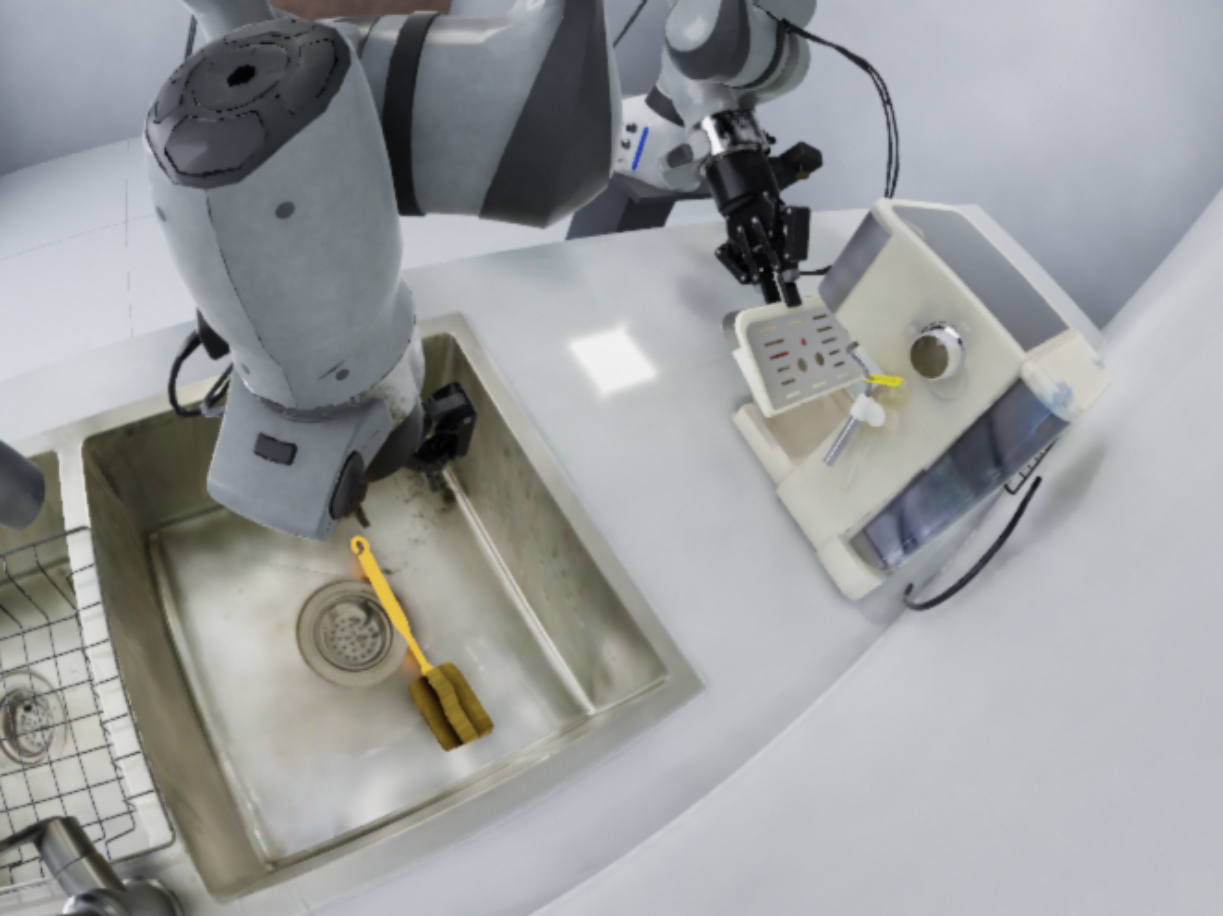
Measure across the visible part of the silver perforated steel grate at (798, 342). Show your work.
Physical size ≈ 9.0 cm
Endpoints: (788, 314), (818, 393)
Size in pixels = sqrt((818 - 788)^2 + (393 - 314)^2) = 85 px
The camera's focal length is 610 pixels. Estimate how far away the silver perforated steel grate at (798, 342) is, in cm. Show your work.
Depth = focal length * physical size / size in pixels = 610 * 9.0 / 85 = 64.6 cm
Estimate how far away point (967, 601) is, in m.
0.399
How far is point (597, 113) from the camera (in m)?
0.226
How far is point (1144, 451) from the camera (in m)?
0.309
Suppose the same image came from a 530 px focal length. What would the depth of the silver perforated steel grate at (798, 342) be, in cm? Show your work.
Depth = focal length * physical size / size in pixels = 530 * 9.0 / 85 = 56.1 cm
